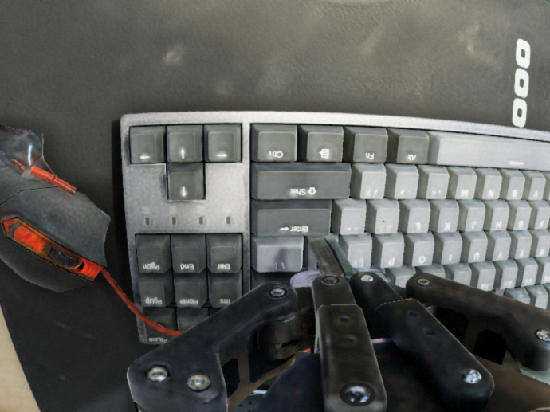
Q: Compared with the surface at [515, 105], is the surface at [121, 30] closer to the camera?
[A] No [B] Yes
A: B
Q: What distance separates the surface at [97, 410] from the camera?
[A] 0.262 m [B] 0.177 m
A: A
Q: The red cable at pixel [122, 294] vs the surface at [65, 355], which is nearer the lens?
[A] the red cable at pixel [122, 294] [B] the surface at [65, 355]
A: A
Q: Camera-to-surface at [259, 229] range?
[A] 0.417 m [B] 0.196 m
A: B
